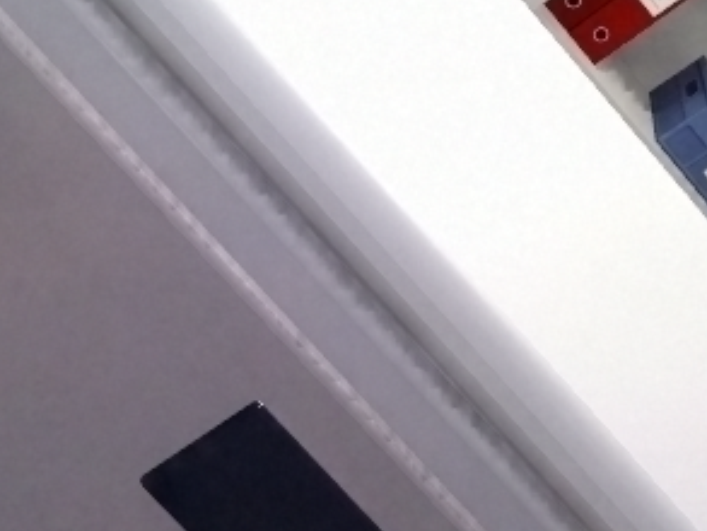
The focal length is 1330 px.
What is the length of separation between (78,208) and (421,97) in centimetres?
5.1

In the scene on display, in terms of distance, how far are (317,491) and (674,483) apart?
0.04 meters

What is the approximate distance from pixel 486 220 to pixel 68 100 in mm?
55

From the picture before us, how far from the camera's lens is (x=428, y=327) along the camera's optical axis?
0.492 feet

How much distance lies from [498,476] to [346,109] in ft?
0.15

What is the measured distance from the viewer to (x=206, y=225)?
0.15 metres

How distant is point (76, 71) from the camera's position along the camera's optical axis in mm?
143

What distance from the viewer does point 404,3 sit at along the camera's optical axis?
197 mm

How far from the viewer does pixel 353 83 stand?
15.7cm

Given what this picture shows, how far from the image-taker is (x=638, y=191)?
0.25 m

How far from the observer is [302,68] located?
14.6cm

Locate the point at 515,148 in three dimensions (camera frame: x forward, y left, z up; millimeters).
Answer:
(199, -23, 17)

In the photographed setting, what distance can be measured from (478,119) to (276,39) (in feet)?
0.18

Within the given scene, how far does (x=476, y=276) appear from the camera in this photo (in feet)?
0.50

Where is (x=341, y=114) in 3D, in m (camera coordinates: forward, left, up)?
(0.148, 0.001, 0.017)

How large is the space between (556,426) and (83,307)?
2.17 inches

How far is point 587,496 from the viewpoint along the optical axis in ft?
0.52

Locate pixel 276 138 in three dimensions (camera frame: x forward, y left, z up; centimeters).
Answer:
(14.2, 0.8, 1.4)
